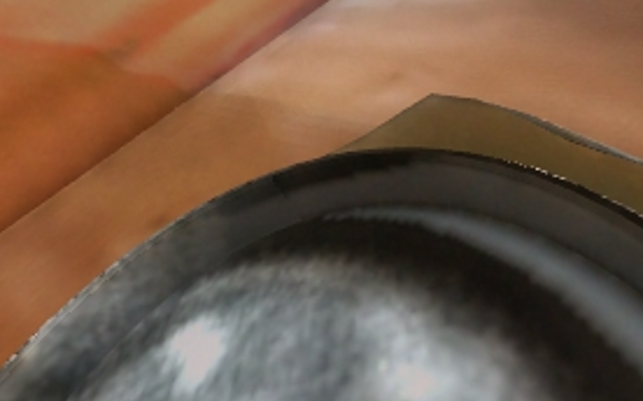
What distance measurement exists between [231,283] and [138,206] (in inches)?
2.82

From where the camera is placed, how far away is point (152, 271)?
0.246ft

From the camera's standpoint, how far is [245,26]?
192mm

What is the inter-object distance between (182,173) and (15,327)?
0.05 m

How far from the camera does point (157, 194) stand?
0.13 m

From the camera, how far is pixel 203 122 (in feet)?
0.53

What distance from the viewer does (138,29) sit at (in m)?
0.17

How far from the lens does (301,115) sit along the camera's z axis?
133 mm

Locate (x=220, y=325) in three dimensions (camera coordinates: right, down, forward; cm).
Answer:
(-1.4, 1.7, 6.9)

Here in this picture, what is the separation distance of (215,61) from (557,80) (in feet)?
0.47

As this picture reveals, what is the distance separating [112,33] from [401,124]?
12.5 cm

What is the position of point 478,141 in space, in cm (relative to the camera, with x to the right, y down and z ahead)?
(2.9, -1.2, 7.8)

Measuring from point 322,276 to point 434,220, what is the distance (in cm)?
1.8

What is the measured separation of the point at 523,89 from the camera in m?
0.10

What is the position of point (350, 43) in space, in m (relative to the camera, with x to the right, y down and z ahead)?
(0.012, -0.062, 0.161)

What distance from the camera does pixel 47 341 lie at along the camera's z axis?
0.231ft

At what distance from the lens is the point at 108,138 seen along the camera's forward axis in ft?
0.56
